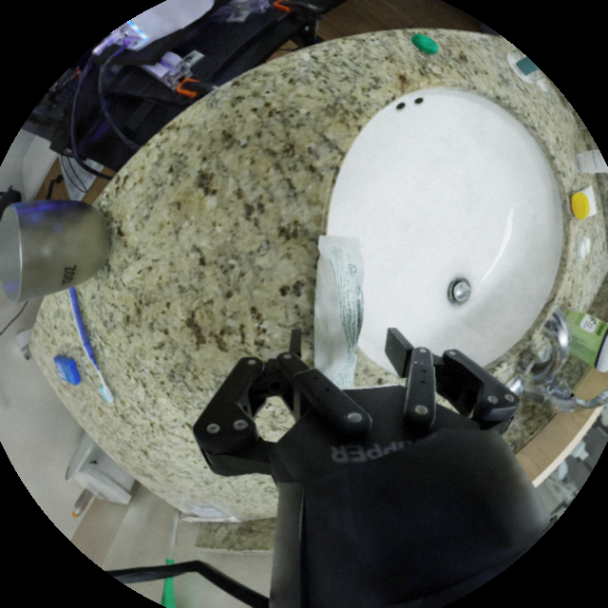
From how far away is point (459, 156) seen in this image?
24.5cm

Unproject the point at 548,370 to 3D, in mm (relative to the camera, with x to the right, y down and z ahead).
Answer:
(296, 81, 155)

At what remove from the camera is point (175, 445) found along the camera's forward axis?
0.243 m

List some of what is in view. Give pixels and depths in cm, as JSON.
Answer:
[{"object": "blue toothbrush", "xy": [86, 345], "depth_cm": 19.1}, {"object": "silver tap", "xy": [545, 401], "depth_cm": 16.2}, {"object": "crumpled white toothpaste tube", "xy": [345, 256], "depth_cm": 15.7}, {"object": "clear flat plastic packet", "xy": [218, 512], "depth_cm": 30.1}, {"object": "metal tap", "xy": [553, 355], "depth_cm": 14.3}, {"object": "silver metal cup", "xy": [58, 249], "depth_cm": 9.9}]

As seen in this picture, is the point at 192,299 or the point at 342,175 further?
the point at 342,175

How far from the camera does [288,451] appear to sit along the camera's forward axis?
0.207ft

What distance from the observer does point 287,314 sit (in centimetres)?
19.3

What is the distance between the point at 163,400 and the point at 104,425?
192 mm

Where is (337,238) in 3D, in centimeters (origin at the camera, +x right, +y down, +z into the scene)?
(2.3, -4.4, 15.2)

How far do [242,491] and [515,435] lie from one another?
1.417 ft

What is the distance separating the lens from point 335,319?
0.163 metres

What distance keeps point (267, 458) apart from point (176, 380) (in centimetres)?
19.4

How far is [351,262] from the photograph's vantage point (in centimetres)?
16.1

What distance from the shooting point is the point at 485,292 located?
338 mm

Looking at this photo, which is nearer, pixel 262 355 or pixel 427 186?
pixel 262 355

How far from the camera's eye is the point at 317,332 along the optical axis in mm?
183

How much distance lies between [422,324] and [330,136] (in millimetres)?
312

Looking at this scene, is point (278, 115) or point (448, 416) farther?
point (278, 115)
